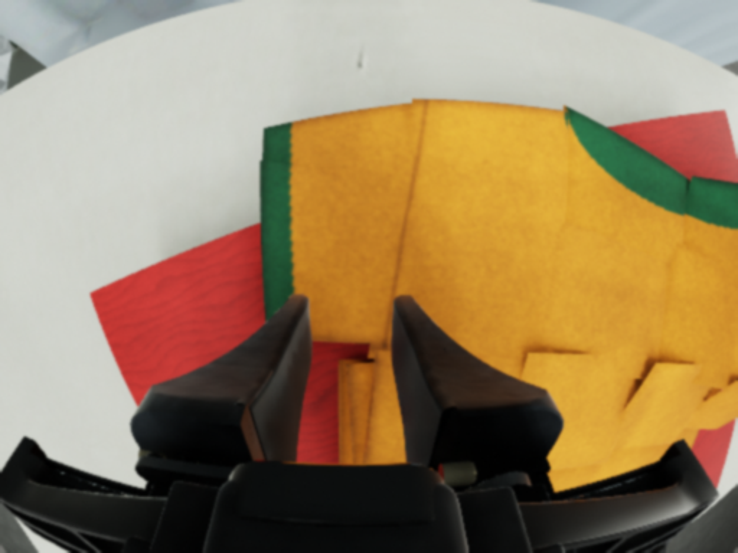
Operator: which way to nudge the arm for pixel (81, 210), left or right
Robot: left
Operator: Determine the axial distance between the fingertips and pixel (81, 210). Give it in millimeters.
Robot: about 117 millimeters
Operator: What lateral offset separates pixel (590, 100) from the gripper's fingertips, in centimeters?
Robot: right by 19.9 centimeters
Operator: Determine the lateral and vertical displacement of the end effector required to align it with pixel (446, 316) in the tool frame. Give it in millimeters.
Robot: right by 42 millimeters, then down by 20 millimeters
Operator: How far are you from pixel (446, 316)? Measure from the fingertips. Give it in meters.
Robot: about 0.055 meters
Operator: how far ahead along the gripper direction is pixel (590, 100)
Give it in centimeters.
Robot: about 17.6 centimeters
